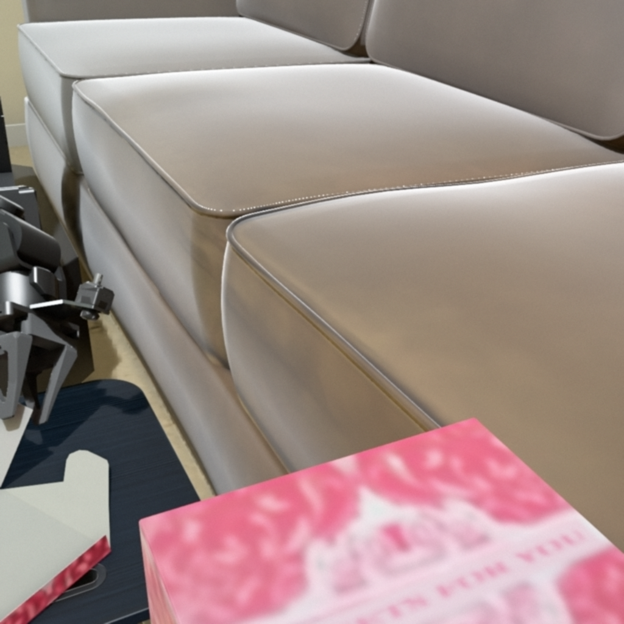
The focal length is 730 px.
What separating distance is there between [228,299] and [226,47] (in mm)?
946

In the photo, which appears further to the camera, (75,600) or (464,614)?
(75,600)

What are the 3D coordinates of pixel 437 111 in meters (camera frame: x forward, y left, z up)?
(0.991, -0.169, 0.270)

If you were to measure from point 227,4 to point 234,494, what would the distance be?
1.929 metres

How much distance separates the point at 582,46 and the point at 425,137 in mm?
241

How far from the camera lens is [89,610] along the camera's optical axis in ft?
1.863

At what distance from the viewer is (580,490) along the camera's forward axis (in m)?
0.361

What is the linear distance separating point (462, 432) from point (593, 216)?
43.5cm

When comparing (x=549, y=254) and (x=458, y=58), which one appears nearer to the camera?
(x=549, y=254)

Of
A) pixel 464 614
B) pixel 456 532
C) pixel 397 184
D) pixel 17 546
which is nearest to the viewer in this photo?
pixel 464 614

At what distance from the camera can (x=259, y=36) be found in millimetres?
1573

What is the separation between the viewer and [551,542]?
0.244m

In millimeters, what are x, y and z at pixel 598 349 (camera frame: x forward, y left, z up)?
(459, -179, -23)

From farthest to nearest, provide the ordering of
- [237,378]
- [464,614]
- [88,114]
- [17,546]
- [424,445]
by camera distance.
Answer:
[88,114]
[237,378]
[17,546]
[424,445]
[464,614]

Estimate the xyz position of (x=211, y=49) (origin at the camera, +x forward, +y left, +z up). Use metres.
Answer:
(1.434, 0.197, 0.514)

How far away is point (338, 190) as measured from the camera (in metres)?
0.753

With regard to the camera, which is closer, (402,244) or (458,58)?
(402,244)

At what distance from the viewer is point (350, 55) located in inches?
58.74

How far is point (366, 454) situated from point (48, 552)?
17.36 inches

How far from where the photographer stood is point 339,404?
19.68 inches

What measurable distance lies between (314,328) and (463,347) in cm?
11.1

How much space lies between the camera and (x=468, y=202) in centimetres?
68.9

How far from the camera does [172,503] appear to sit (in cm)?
67.6
